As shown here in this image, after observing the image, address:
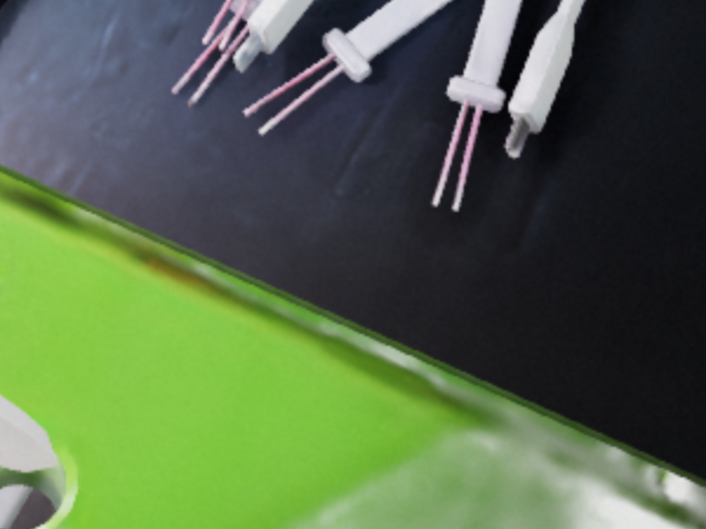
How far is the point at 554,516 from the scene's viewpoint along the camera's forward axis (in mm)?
243

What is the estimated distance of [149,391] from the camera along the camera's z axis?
0.24 m

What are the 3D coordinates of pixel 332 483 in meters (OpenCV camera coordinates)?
(-0.002, 0.024, 0.243)

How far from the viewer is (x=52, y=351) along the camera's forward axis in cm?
24.5

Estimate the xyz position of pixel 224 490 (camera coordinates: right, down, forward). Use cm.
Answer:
(-1.4, 2.5, 24.2)

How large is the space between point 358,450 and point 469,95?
175 mm

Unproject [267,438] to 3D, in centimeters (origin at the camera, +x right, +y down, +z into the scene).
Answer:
(-1.0, 1.9, 24.4)

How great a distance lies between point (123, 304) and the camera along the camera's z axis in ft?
0.81

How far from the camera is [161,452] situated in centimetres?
24.3

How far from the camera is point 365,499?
243 mm

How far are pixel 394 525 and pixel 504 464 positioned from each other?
0.01 meters

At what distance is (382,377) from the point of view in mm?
246

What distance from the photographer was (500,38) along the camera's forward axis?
0.41 m

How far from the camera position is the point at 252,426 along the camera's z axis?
0.800 feet
